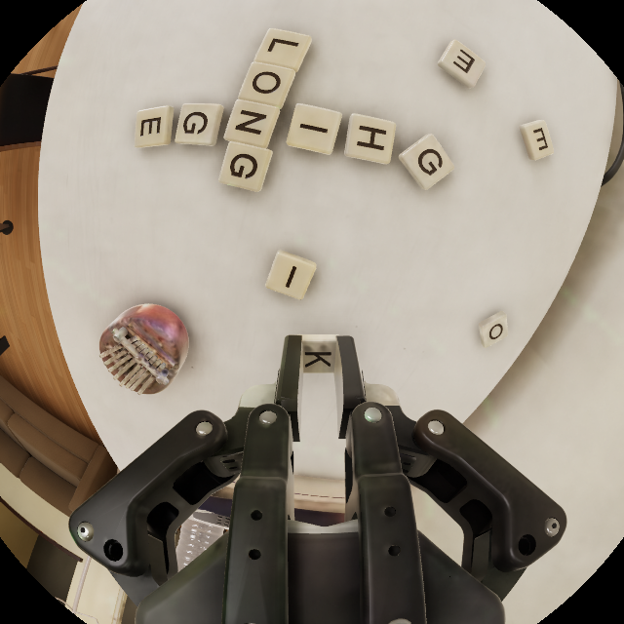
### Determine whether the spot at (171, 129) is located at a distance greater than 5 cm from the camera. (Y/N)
Y

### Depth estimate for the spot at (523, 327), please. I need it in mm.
139 mm

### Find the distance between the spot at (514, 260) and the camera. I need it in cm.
11.7 cm

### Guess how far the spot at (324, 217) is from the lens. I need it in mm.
112 mm

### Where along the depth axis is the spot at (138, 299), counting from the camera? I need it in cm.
13.4 cm

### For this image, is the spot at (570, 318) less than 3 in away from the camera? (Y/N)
N

